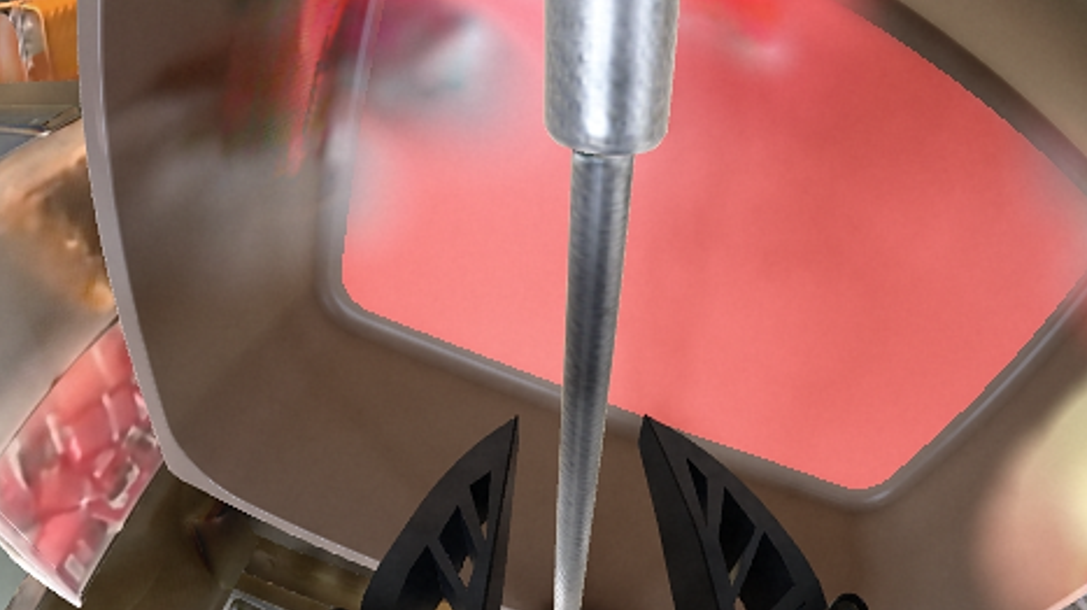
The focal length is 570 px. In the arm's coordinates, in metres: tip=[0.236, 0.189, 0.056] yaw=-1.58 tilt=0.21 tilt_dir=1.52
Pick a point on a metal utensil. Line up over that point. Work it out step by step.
Metal utensil: pixel (611, 64)
Spot straight below the gripper: (591, 371)
Gap right in the image ≈ 0.001 m
Gap up in the image ≈ 0.079 m
Image right, in the arm's axes = (cos(yaw), sin(yaw)) = (cos(-1.58), sin(-1.58)) = (-0.009, -1.000)
Image up, in the arm's axes = (-sin(yaw), cos(yaw)) = (1.000, -0.009)
Move = gap right × image right + gap up × image up = 0.001 × (-0.009, -1.000) + 0.079 × (1.000, -0.009) = (0.079, -0.002) m
Goal = tip + move = (0.236, 0.189) + (0.079, -0.002) = (0.315, 0.187) m
Length of the move = √(0.079² + (-0.002)²) = 0.079 m
Lined up before the move (within 0.02 m)? 0.079 ≥ 0.02, so no
